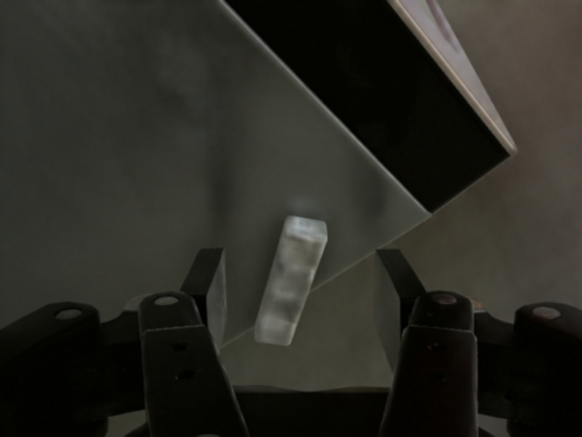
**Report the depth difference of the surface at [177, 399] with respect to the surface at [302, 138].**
Just about -7.7 centimeters.

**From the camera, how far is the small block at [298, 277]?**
Somewhere near 17.7 centimeters.

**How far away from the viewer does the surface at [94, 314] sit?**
Estimated at 11.9 centimeters.

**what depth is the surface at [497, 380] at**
About 11.9 centimeters from the camera.

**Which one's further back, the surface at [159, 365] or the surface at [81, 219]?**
The surface at [81, 219] is the more distant one.

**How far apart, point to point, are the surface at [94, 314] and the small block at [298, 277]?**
Just about 7.1 centimeters.

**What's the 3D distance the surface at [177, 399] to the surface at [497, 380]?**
Looks like 6.7 centimeters.

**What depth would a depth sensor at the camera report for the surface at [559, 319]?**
11.6 centimeters or so.

